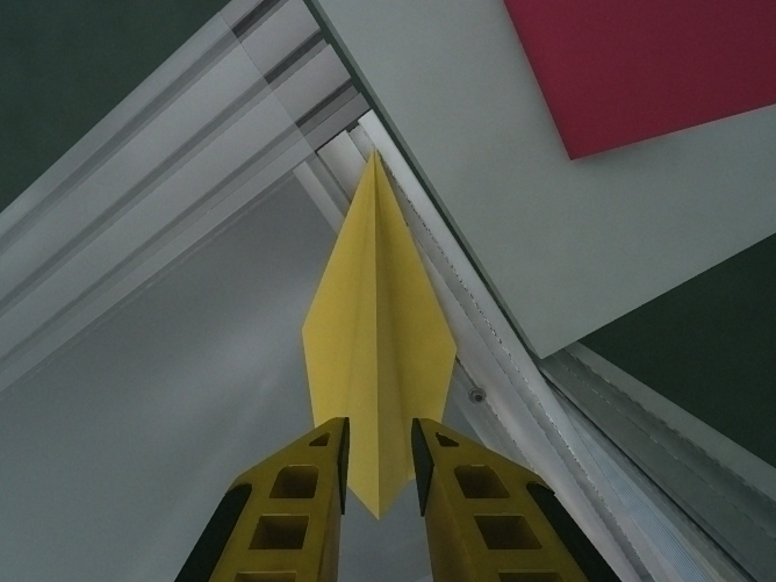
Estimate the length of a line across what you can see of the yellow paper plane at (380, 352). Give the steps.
Actual size ≈ 18.8 cm
Edge pixels: (358, 185), (399, 492)
Size in the image = √((399 - 358)² + (492 - 185)²) = 310 px
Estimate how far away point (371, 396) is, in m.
0.149
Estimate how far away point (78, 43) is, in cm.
85.7
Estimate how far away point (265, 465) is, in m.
0.074
